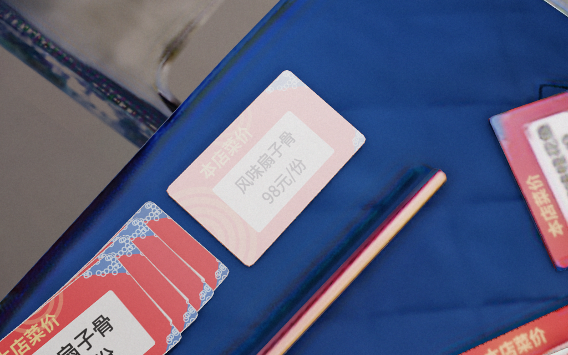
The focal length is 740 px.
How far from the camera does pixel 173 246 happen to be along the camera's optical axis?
0.363 meters

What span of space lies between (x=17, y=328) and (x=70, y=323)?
2.4 cm

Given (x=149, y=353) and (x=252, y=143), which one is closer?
(x=149, y=353)

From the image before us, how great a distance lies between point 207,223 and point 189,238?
0.037ft

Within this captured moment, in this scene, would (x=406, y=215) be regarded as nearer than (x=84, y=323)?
No

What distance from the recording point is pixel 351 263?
36.3 cm

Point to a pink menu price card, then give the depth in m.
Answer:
(257, 184), 0.374 m

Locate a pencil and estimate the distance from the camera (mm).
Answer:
[374, 242], 367 mm

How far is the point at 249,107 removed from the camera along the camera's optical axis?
0.384 meters

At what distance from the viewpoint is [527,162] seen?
394 millimetres

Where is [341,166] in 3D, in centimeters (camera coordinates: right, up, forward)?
(3.0, 0.6, 38.2)

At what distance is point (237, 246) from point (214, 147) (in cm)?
5.2

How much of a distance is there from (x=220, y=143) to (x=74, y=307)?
0.106 metres

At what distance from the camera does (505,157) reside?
1.292 feet

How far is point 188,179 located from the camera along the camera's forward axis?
371mm

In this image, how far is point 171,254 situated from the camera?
0.361 m

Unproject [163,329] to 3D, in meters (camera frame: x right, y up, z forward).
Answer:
(-0.057, -0.071, 0.350)

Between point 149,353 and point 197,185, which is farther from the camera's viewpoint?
point 197,185

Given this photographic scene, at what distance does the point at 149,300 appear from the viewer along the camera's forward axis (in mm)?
352
